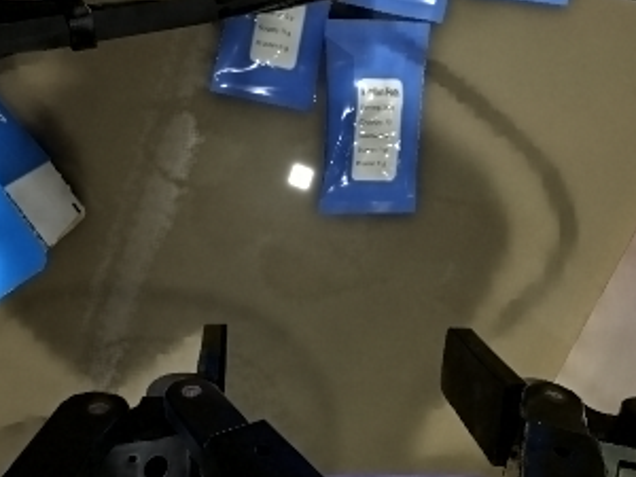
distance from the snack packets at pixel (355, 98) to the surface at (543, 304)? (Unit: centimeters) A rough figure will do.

approx. 16 cm

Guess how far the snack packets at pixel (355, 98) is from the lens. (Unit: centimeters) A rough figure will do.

approx. 25 cm

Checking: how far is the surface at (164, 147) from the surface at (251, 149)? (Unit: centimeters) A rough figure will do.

approx. 4 cm

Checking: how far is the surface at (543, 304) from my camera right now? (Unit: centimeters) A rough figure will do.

approx. 30 cm

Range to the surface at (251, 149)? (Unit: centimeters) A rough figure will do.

approx. 26 cm

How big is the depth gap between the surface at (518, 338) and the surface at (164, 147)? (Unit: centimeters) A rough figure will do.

approx. 5 cm

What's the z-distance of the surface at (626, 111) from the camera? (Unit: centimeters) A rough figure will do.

approx. 28 cm

